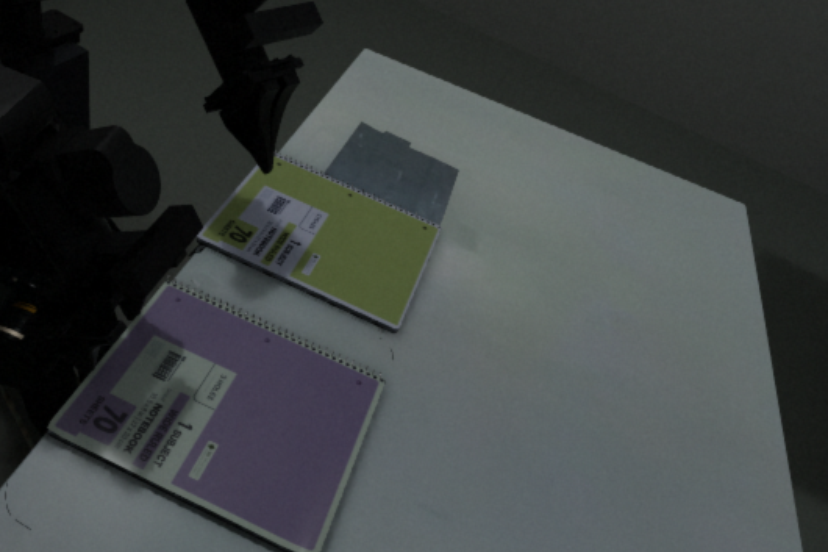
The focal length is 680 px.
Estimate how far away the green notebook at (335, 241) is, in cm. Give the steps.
Actual size ~ 26.0 cm
Edge pixels: (231, 195), (419, 279)
Size in pixels = sqrt((419 - 231)**2 + (279 - 195)**2) = 206 px
Depth = focal length * actual size / size in pixels = 680 * 26.0 / 206 = 85.8 cm
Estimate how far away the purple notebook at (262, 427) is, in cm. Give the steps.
Actual size ~ 26.1 cm
Edge pixels: (108, 351), (351, 471)
Size in pixels = sqrt((351 - 108)**2 + (471 - 351)**2) = 271 px
Depth = focal length * actual size / size in pixels = 680 * 26.1 / 271 = 65.5 cm
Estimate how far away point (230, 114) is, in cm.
76.5
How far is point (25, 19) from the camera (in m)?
1.03
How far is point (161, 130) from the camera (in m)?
2.10
